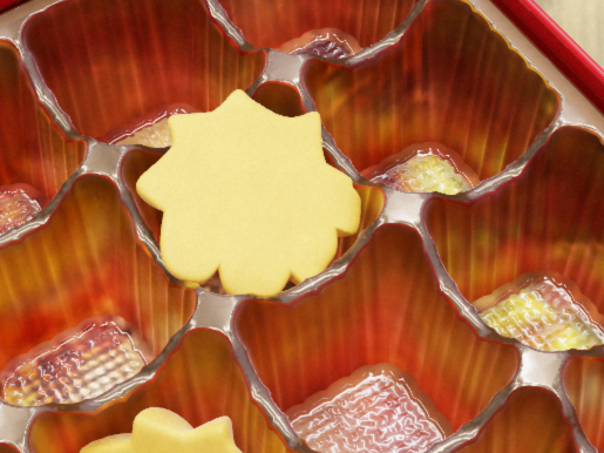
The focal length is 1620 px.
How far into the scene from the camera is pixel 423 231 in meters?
0.313

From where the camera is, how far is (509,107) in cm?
34.9

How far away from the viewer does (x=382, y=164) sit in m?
0.377

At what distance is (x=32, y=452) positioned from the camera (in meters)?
0.287

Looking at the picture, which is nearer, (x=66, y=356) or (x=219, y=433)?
(x=219, y=433)

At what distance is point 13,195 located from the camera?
14.77 inches

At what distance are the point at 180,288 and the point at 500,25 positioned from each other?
9.0cm

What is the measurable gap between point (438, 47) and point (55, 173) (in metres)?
0.089

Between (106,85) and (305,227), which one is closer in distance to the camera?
(305,227)

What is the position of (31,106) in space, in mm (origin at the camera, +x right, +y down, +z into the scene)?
(-59, -26, 350)

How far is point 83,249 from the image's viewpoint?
1.101ft

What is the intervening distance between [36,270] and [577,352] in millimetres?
112

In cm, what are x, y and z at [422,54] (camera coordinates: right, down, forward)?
(2.7, -3.8, 35.7)

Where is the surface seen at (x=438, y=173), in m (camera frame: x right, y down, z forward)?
(0.032, -0.012, 0.377)

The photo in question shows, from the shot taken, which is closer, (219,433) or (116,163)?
(219,433)

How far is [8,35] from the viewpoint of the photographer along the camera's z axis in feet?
1.123

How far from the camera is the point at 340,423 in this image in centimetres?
34.0

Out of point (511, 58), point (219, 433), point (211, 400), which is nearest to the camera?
point (219, 433)

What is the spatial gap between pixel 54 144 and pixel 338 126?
0.063 m

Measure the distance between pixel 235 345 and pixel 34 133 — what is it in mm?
85

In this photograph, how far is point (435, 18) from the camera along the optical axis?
0.352 meters

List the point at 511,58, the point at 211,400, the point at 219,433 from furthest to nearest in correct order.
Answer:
the point at 511,58, the point at 211,400, the point at 219,433
